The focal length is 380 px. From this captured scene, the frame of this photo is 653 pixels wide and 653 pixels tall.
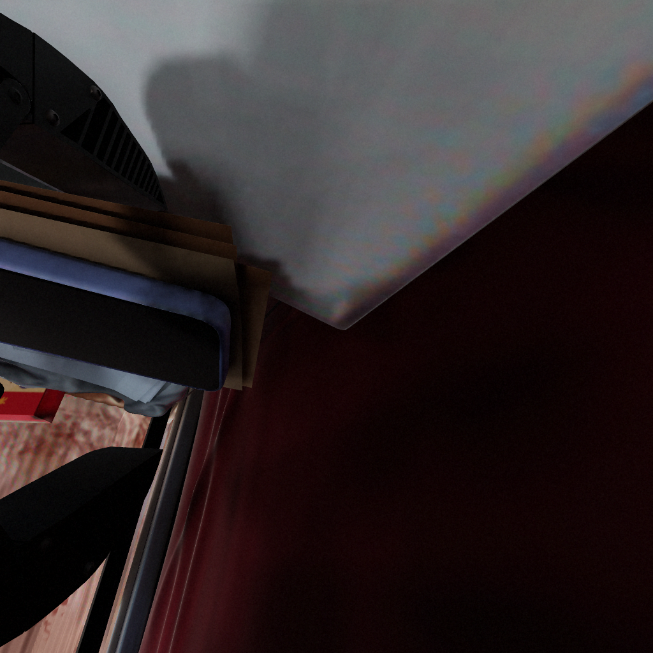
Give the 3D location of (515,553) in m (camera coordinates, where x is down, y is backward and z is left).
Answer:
(0.181, -0.306, -0.151)

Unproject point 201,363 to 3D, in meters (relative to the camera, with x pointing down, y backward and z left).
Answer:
(0.017, -0.175, 0.057)

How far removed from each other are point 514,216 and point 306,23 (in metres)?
0.403

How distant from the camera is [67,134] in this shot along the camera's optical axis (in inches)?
4.26

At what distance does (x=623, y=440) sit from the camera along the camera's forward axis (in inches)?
10.83

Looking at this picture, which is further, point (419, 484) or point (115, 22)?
point (419, 484)

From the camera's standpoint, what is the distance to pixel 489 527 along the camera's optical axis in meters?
0.333

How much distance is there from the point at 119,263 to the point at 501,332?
1.233 feet

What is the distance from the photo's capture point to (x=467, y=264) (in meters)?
0.492

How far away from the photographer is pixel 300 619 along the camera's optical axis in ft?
1.603

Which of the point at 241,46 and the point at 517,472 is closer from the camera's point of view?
the point at 241,46

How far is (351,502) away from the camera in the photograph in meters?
0.496

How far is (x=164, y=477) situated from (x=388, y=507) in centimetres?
123.6

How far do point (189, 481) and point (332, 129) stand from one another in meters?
1.220

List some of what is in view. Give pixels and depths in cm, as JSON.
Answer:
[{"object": "black phone", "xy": [81, 308], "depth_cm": 14.9}]

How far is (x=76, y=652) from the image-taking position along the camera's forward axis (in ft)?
2.032

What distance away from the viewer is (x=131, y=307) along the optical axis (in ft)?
0.467

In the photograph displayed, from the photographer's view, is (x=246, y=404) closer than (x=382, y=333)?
No
